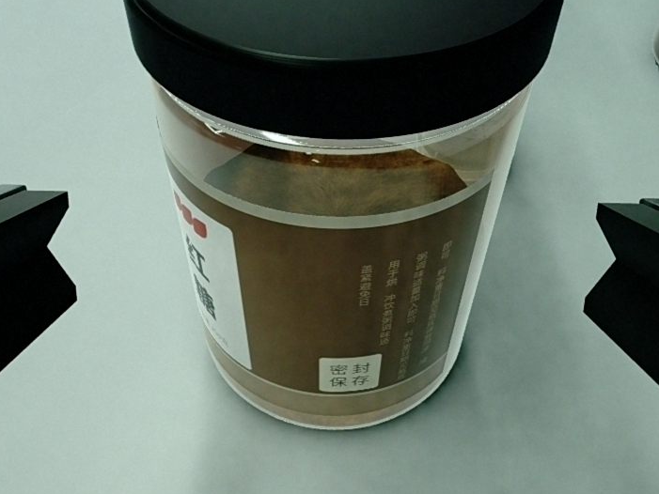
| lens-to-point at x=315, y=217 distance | 12 centimeters. |
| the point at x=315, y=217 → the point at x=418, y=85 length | 3 centimeters. |
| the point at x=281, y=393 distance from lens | 17 centimeters. |
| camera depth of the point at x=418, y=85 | 10 centimeters. |
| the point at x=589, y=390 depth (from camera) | 20 centimeters. |
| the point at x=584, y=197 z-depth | 26 centimeters. |
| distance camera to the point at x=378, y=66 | 10 centimeters. |
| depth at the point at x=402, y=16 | 11 centimeters. |
